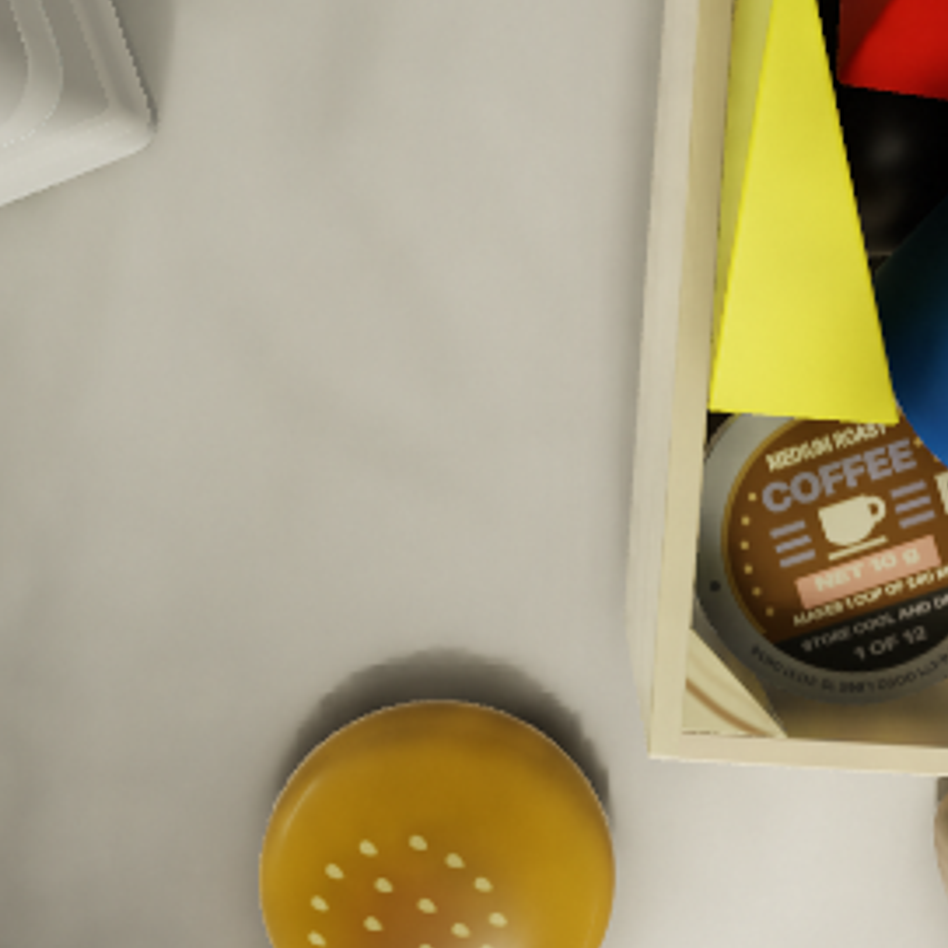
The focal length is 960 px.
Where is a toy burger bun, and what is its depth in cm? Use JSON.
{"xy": [470, 893], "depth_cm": 18.0}
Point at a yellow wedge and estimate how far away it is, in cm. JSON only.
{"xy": [774, 295], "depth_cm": 11.8}
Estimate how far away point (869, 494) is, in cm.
14.0
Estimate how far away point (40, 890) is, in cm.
19.8
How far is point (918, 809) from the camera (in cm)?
19.6
